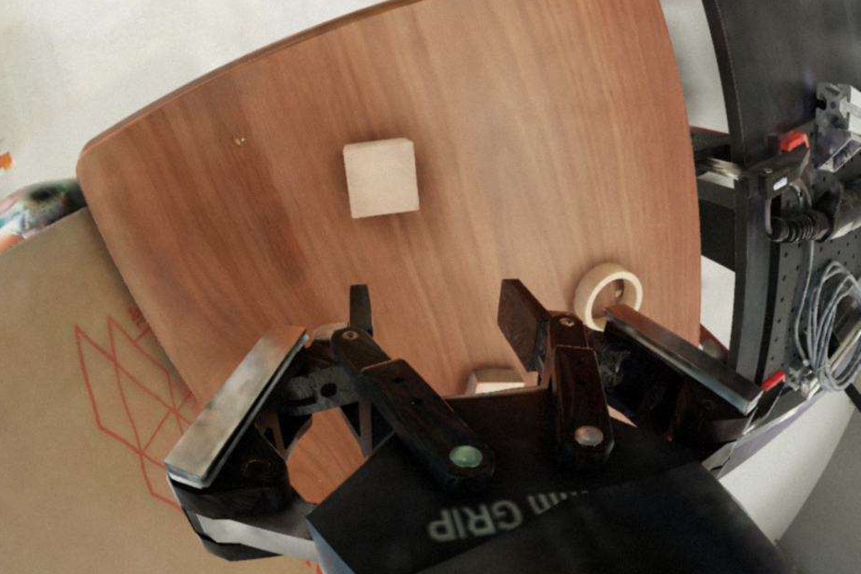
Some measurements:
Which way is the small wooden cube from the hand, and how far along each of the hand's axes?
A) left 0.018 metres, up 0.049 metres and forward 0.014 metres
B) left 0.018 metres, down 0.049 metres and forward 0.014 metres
A)
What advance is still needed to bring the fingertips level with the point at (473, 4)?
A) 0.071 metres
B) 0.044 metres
B)
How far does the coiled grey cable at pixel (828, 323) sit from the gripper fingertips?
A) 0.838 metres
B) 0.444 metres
B)
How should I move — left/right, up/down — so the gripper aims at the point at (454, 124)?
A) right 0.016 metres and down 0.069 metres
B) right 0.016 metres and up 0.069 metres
B)
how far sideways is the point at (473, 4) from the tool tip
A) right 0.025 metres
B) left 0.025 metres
A)
